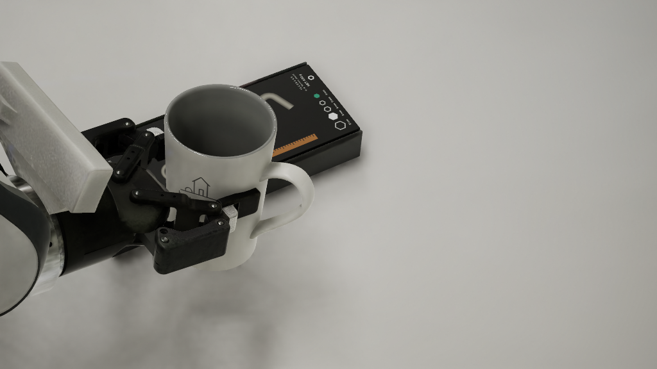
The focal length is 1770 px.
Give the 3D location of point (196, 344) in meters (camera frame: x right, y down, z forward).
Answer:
(-0.105, 0.127, 1.404)

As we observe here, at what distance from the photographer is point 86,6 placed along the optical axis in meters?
1.65

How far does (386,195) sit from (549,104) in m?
0.19

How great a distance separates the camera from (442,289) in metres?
1.46

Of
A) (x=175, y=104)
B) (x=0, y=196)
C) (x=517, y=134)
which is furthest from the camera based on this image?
(x=517, y=134)

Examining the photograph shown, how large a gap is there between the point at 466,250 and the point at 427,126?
0.14m

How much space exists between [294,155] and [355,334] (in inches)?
6.78

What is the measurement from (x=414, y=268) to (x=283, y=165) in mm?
198

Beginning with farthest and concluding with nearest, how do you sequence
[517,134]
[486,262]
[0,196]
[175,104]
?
[517,134] > [486,262] > [175,104] > [0,196]

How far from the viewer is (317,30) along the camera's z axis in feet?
5.42

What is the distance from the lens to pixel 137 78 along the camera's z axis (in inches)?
62.65

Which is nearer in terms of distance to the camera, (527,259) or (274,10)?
(527,259)

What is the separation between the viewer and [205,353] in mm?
1399

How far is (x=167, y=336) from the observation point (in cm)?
140.7

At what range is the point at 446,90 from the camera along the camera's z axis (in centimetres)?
161.3

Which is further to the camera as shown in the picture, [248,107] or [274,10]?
[274,10]

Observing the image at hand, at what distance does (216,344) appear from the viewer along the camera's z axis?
1.41m

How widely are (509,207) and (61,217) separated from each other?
1.460ft

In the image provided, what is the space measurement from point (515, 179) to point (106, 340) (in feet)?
1.29

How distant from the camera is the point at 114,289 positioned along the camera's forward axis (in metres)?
1.43

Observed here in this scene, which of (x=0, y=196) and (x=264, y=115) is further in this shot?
(x=264, y=115)

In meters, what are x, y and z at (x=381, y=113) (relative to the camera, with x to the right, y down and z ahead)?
(0.047, -0.064, 1.588)

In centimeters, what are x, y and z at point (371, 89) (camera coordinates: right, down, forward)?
(3.9, -8.6, 160.6)
